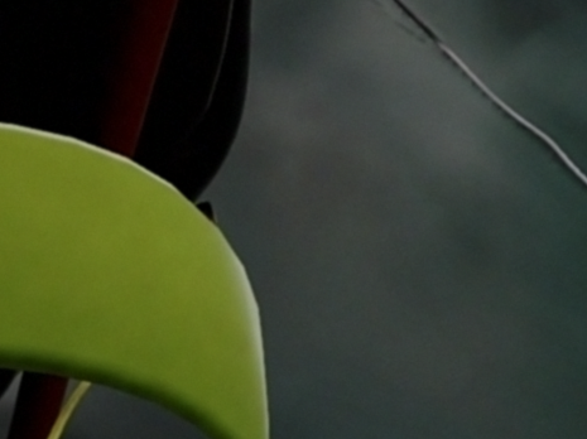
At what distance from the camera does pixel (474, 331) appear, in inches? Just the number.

61.6

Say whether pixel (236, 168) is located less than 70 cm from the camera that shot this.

No.

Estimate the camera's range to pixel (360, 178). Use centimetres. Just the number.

169.8

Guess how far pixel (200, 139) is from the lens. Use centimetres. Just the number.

81.4

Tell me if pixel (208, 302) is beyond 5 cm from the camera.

Yes.

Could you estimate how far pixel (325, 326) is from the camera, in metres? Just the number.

1.494

